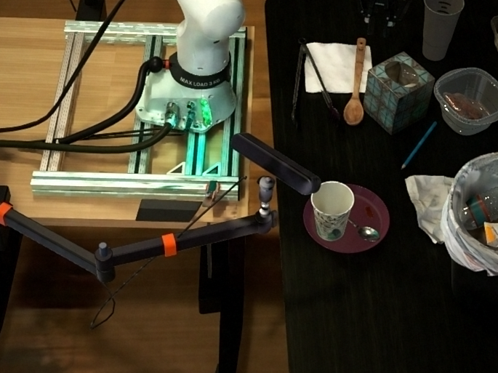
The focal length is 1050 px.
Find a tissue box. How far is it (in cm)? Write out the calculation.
Pixel: (407, 107)
Edges: (373, 118), (422, 66)
Span in pixels = √((422 − 373)² + (118 − 66)²) = 71 px
Real span ≈ 17.0 cm
Depth = focal length × real span / span in pixels = 1050 × 17.0 / 71 = 251.4 cm
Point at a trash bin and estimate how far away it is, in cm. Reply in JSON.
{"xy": [475, 265], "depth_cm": 193.4}
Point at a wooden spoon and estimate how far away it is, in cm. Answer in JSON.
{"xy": [354, 115], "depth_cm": 249.0}
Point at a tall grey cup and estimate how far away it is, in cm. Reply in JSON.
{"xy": [435, 22], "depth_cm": 252.8}
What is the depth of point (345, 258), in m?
2.220
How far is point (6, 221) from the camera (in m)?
1.785
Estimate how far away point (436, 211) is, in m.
2.306
